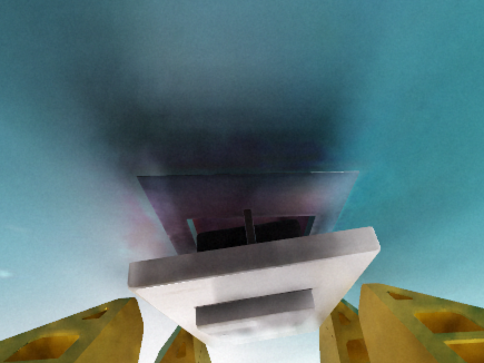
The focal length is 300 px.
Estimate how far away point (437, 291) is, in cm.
19.0
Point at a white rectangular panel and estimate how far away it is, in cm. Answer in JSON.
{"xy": [228, 307], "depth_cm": 8.8}
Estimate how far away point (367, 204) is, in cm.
9.9
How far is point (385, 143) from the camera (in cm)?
7.5
